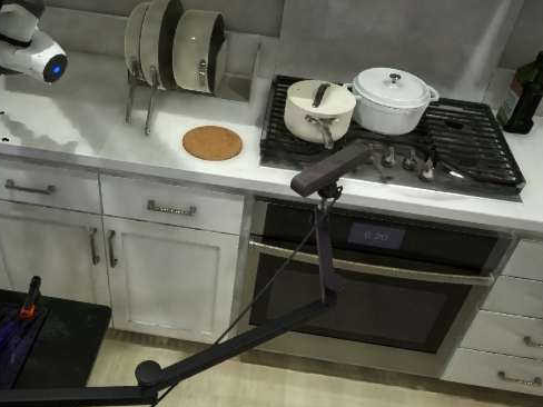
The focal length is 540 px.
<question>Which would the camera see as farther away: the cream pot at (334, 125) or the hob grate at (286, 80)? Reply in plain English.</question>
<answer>I'd go with the hob grate.</answer>
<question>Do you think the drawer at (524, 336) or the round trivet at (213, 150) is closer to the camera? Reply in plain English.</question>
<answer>It's the round trivet.</answer>
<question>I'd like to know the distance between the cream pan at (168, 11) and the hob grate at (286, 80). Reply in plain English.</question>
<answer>It comes to 1.6 feet.</answer>
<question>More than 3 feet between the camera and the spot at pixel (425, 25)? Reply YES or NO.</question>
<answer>YES</answer>
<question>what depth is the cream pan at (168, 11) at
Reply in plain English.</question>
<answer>I'd estimate 6.1 feet.</answer>
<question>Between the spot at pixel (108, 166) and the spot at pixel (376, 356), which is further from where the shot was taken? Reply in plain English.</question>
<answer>That's the spot at pixel (376, 356).</answer>
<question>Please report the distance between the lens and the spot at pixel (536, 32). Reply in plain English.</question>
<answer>Estimated at 6.2 feet.</answer>
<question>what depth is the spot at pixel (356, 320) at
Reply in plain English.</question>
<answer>Estimated at 6.2 feet.</answer>
